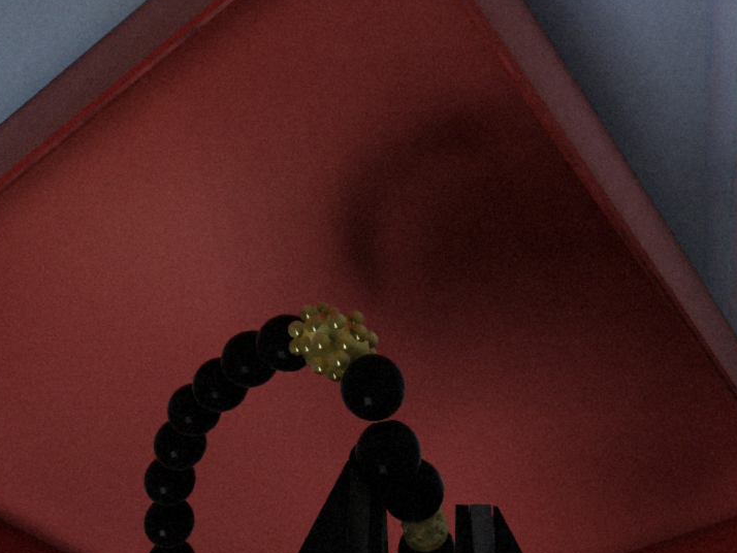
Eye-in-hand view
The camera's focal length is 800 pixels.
### The black bead bracelet seen at (269, 350) or the spot at pixel (275, 527): which one is farther away from the camera? Use a full sentence.
Between the black bead bracelet seen at (269, 350) and the spot at pixel (275, 527), the object deeper in the scene is the spot at pixel (275, 527).

### How far does the camera sit from the spot at pixel (44, 368), in m? Use a full sentence.
The distance from the camera to the spot at pixel (44, 368) is 0.23 m.

### Looking at this photo, what's the depth of the spot at pixel (469, 84), in m? Use a full sentence.
The spot at pixel (469, 84) lies at roughly 0.16 m from the camera.

### How far from the black bead bracelet seen at (269, 350) is the spot at pixel (314, 37), in m? Use a full sentence.
Measured point to point, the spot at pixel (314, 37) and the black bead bracelet seen at (269, 350) are 0.08 m apart.

### Find the depth of the spot at pixel (314, 37). (in m) Use a full sentence.
The estimated depth of the spot at pixel (314, 37) from the camera is 0.16 m.

### Find the depth of the spot at pixel (197, 134). (in m) Use a full sentence.
By my estimate, the spot at pixel (197, 134) is 0.18 m from the camera.

### dist the spot at pixel (469, 84) to the spot at pixel (197, 134), in m? Use a full sentence.
The straight-line distance between the spot at pixel (469, 84) and the spot at pixel (197, 134) is 0.06 m.

